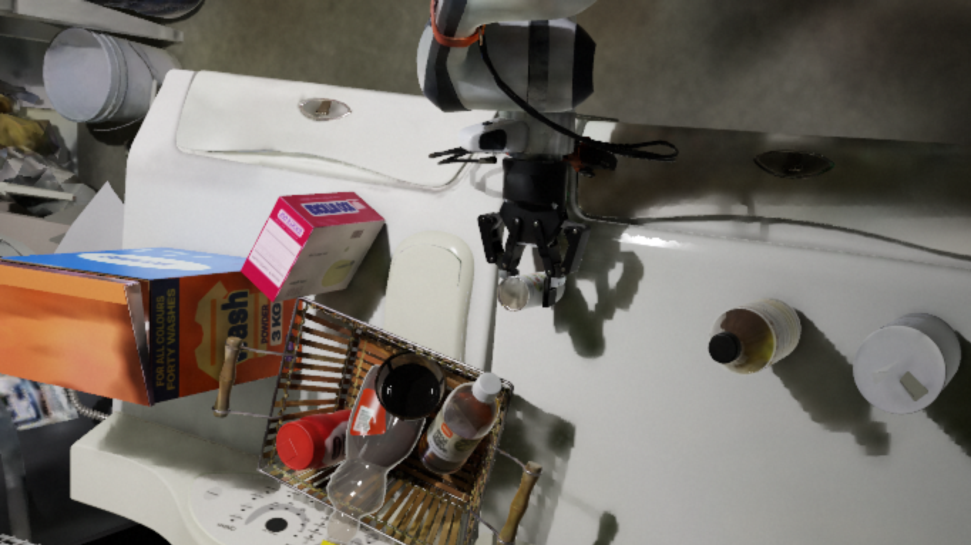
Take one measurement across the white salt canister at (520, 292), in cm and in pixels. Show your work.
True size ≈ 5.5 cm
Edge pixels: (496, 296), (543, 289)
Apparent size = sqrt((543 - 496)^2 + (296 - 289)^2) = 48 px
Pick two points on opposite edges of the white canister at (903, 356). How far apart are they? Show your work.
True size ≈ 8.4 cm
Edge pixels: (883, 326), (933, 401)
Apparent size = sqrt((933 - 883)^2 + (401 - 326)^2) = 90 px
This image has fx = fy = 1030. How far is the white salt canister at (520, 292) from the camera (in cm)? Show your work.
Distance = focal length * true size / apparent size = 1030 * 5.5 / 48 = 118.0 cm
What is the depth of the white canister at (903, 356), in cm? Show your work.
Distance = focal length * true size / apparent size = 1030 * 8.4 / 90 = 96.1 cm
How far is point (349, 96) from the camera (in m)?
1.491
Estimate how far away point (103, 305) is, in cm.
122.2
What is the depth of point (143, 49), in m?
2.674
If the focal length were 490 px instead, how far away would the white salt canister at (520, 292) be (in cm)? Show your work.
Distance = focal length * true size / apparent size = 490 * 5.5 / 48 = 56.1 cm
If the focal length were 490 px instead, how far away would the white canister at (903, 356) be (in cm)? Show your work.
Distance = focal length * true size / apparent size = 490 * 8.4 / 90 = 45.7 cm
